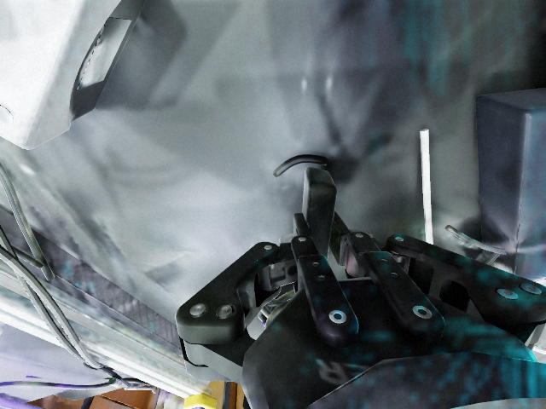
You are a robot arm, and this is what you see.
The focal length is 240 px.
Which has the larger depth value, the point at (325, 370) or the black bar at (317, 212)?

the black bar at (317, 212)

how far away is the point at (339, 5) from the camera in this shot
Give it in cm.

around 11.9 cm

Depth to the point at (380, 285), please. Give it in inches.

around 3.5 in

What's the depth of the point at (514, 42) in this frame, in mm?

around 132 mm

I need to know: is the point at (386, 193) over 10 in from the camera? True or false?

false

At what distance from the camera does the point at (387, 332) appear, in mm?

around 74 mm

